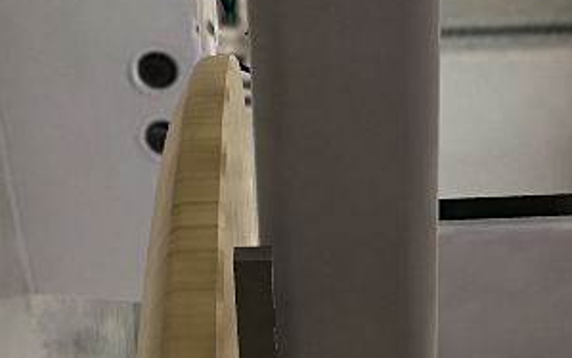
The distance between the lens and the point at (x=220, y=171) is 23.4cm.
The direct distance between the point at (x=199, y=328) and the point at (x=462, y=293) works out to 29.3cm.
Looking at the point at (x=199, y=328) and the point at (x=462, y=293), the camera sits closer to the point at (x=199, y=328).
